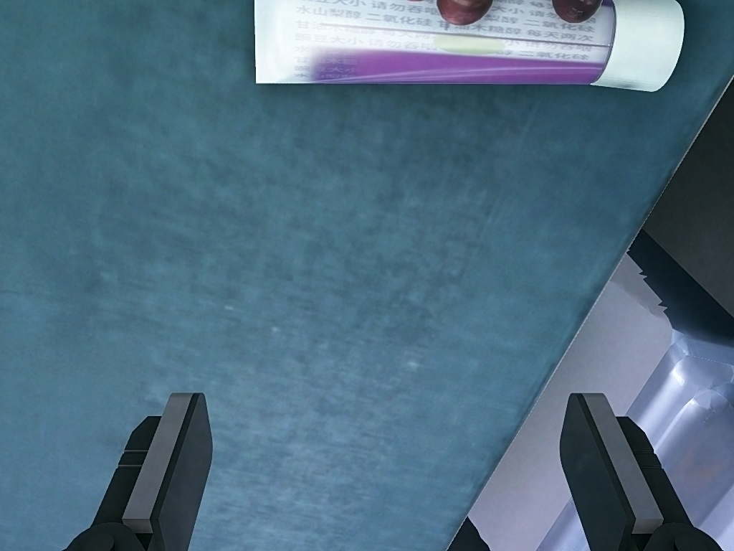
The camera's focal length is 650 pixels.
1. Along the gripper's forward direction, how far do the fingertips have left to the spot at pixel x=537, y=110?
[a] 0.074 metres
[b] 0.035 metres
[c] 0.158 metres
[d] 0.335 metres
c
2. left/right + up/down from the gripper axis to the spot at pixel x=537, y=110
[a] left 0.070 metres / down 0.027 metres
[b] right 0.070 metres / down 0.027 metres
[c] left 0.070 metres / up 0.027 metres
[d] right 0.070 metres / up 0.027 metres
d
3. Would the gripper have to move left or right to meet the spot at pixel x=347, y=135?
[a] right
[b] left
b
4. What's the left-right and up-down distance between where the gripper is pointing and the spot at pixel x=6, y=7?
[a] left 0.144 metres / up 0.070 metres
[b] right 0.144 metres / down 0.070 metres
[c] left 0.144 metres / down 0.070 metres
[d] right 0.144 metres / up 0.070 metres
a
